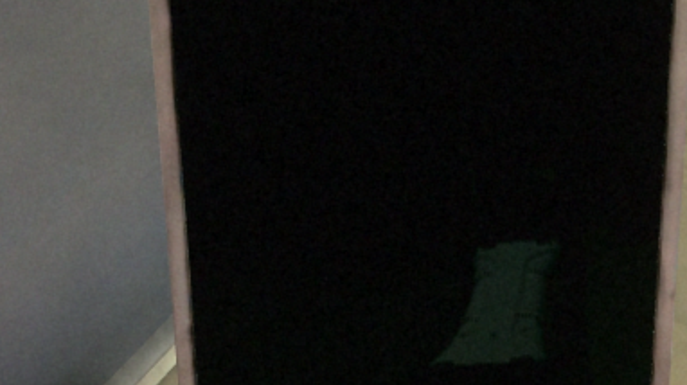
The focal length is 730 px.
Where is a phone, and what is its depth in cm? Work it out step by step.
Position in the image: (409, 193)
Opposite edges: (158, 135), (684, 135)
Apparent span = 684 − 158 = 526 px
Actual span ≈ 7.4 cm
Distance = focal length × actual span ÷ apparent span = 730 × 7.4 ÷ 526 = 10.3 cm
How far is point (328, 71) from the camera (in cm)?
10.3
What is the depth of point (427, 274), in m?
0.11
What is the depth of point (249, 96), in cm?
10.3
